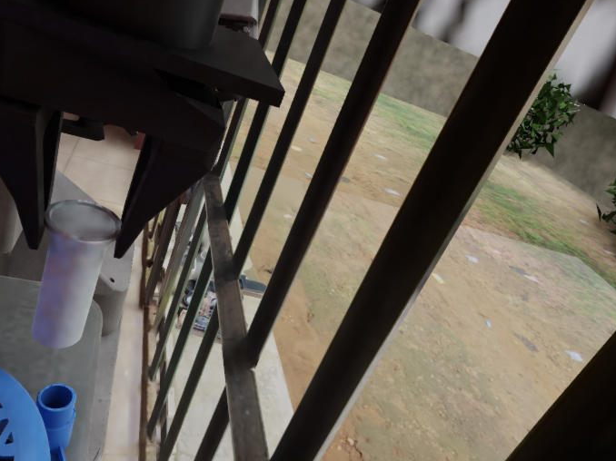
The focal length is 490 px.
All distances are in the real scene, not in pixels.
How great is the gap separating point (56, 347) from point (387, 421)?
1789 millimetres

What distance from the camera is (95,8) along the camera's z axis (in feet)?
0.450

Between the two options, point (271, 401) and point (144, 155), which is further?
point (271, 401)

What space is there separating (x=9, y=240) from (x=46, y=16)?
1.779 feet

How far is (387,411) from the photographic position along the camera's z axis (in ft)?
6.165

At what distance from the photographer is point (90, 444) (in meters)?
0.720

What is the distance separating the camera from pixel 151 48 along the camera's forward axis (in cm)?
14.2

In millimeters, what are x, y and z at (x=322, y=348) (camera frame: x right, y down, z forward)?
(58, 500, 2062)

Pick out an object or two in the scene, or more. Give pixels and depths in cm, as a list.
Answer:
- white plastic cylinder [78,255]: 20.1 cm

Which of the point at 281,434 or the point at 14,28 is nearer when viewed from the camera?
the point at 14,28

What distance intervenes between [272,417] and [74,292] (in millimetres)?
1229

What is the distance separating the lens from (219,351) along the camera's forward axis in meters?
1.475

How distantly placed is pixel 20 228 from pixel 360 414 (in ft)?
4.890

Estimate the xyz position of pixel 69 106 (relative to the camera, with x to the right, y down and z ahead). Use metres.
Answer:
(-0.072, -0.037, 0.147)

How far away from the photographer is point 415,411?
1934 millimetres

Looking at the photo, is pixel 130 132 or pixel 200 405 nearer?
pixel 130 132

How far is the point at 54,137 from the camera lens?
0.194 meters

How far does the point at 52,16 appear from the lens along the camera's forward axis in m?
0.132
